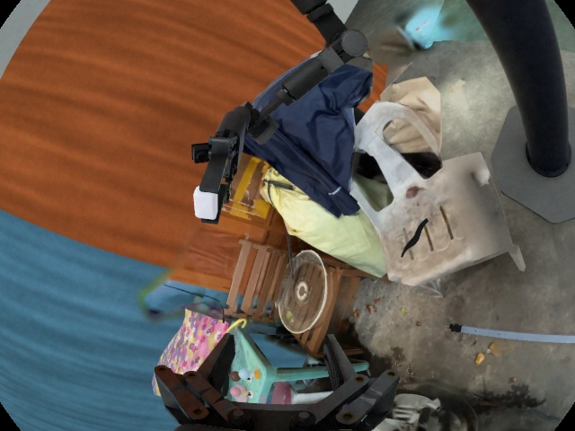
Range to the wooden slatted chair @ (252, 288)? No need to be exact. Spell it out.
One hundred ten centimetres.
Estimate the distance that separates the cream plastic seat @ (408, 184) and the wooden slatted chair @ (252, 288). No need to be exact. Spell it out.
Eighty-three centimetres.
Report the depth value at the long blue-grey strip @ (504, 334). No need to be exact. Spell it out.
Fifty-one centimetres.
